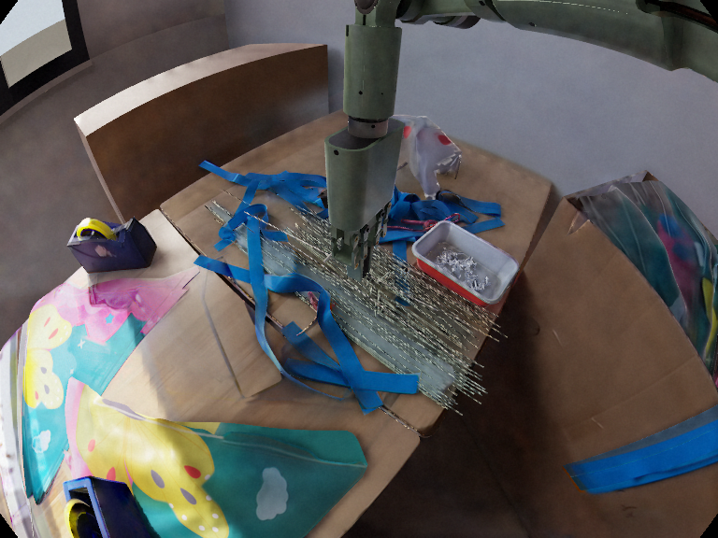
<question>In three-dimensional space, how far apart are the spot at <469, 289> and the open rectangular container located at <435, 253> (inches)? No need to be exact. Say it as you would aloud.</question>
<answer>five inches</answer>
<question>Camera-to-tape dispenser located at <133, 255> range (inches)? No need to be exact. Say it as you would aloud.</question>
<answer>nineteen inches</answer>
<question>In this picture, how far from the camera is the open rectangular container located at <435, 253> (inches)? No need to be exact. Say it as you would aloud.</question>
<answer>twenty-one inches</answer>
